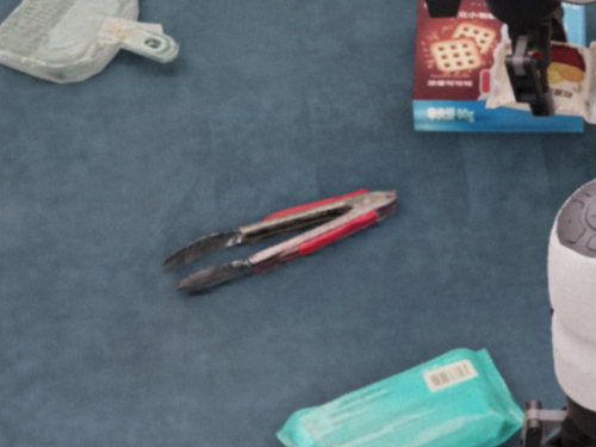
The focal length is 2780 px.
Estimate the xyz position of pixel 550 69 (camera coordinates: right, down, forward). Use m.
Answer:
(0.237, -0.145, 2.612)

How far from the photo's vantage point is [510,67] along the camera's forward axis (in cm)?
251.7

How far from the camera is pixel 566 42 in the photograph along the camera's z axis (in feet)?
8.648

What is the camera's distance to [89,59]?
2791 millimetres

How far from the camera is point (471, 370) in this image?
2.501 m

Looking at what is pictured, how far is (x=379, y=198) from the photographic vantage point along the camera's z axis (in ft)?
8.720

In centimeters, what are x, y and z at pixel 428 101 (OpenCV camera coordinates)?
(12.7, -11.8, 269.5)

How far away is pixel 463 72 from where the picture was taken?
8.893 feet

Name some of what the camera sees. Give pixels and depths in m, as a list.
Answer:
- light green dustpan (54, 44): 2.809 m

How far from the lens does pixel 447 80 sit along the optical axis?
270.6 centimetres

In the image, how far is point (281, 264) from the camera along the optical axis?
264.7 centimetres
